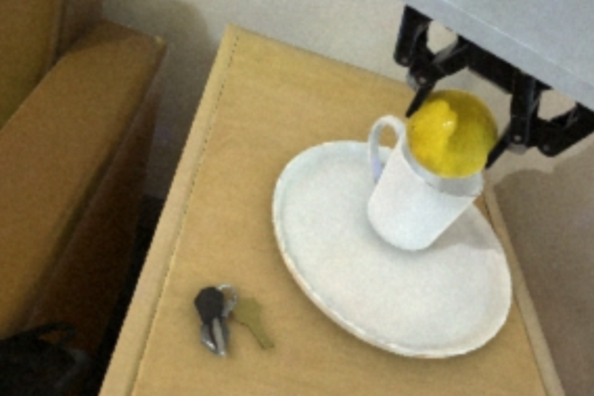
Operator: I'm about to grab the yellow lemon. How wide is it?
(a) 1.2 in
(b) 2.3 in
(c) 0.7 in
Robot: b
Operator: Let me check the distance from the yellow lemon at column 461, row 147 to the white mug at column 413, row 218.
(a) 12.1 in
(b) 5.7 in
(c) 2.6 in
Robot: b
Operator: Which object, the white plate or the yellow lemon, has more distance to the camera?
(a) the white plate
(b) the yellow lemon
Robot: a
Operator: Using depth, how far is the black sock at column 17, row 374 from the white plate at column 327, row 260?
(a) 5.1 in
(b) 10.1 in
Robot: b
